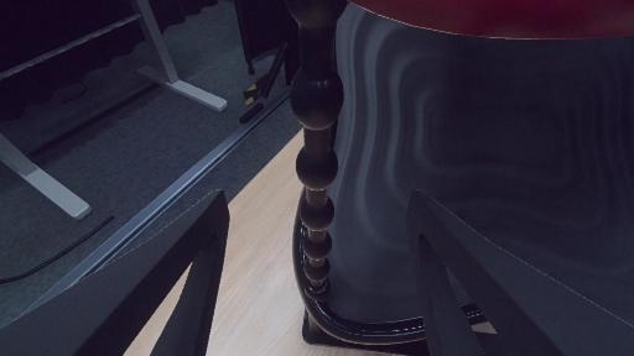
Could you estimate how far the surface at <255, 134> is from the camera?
147.1 cm.
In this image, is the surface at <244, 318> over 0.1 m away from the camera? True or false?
True.
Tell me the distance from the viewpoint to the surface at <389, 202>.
22.7 cm.
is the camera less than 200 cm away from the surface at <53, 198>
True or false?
True.
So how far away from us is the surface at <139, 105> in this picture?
160.8 cm.
